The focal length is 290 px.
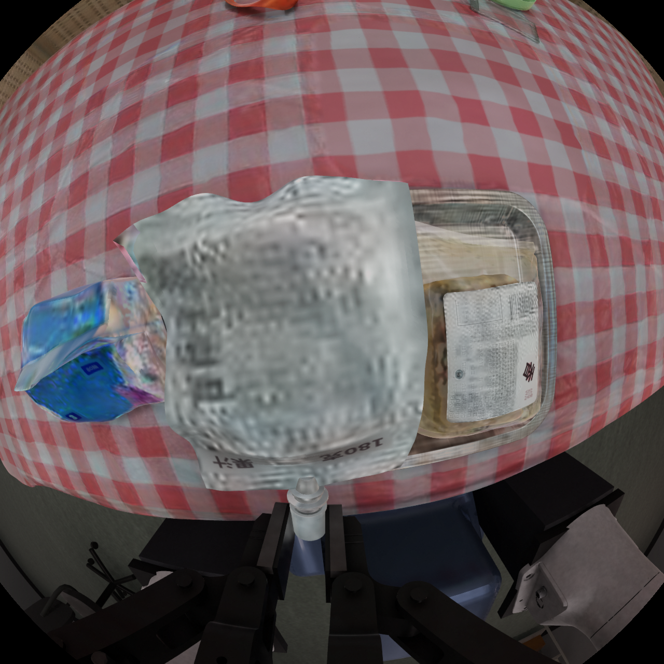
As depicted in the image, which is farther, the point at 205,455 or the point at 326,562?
the point at 205,455

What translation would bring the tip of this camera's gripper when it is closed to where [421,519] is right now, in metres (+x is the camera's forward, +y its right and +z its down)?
(0.246, 0.140, 0.194)

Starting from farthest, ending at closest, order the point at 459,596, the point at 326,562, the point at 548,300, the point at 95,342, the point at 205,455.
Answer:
the point at 459,596 > the point at 548,300 > the point at 95,342 > the point at 205,455 > the point at 326,562

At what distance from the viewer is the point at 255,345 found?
3.25 inches

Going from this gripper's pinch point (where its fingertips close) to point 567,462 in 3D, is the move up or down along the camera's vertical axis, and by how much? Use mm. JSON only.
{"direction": "down", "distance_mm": 127}

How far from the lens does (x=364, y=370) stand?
0.083m

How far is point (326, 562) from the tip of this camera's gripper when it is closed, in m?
0.029

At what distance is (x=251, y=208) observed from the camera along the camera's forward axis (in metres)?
0.081

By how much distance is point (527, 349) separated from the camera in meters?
0.134

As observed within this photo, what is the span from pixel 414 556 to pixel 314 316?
36.4 cm

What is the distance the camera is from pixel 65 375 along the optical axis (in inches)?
5.44

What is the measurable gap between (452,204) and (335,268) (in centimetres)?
13.2

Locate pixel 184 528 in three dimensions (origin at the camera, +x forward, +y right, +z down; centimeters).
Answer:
(29.4, -20.3, 27.1)

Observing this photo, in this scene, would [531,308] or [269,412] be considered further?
[531,308]

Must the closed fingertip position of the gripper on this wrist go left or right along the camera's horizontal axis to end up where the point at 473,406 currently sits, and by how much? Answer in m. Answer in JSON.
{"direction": "right", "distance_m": 0.086}

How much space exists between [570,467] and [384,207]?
482 mm

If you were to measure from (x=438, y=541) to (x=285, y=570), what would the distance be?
328mm

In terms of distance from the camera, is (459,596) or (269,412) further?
(459,596)

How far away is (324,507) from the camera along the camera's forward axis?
96 mm

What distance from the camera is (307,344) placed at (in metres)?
0.082

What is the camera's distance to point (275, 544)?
0.076 metres

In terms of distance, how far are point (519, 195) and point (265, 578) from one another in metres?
0.253

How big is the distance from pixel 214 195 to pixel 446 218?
15.4 centimetres

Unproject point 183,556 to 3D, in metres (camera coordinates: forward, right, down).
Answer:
(0.241, -0.181, 0.274)

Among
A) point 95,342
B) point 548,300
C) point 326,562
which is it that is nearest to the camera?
point 326,562

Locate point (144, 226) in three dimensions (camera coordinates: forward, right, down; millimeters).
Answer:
(71, -58, -33)

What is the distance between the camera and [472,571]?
0.224m
